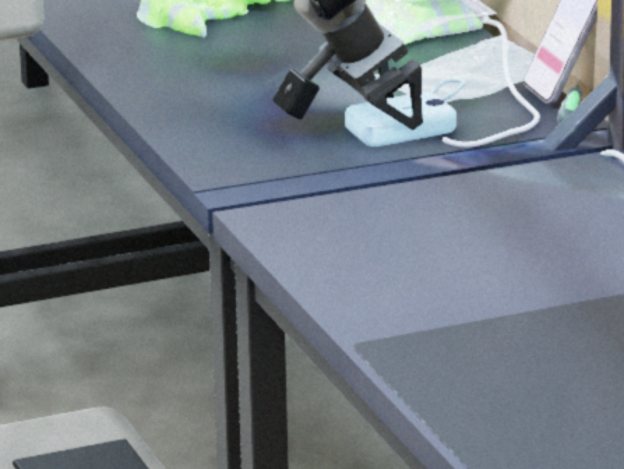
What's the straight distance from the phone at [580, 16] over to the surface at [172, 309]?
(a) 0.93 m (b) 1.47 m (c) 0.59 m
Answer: b
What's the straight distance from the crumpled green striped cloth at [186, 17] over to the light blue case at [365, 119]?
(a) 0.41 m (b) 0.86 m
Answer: a
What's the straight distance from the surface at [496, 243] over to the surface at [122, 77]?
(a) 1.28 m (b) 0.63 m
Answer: b
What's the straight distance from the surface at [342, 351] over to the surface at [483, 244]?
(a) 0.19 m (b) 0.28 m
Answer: b
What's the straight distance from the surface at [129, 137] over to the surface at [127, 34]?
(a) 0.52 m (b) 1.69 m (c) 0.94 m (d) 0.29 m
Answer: d
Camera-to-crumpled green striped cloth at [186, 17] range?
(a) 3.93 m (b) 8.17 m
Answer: a
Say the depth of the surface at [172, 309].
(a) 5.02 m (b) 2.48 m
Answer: a
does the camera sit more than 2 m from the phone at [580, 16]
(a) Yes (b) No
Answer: a
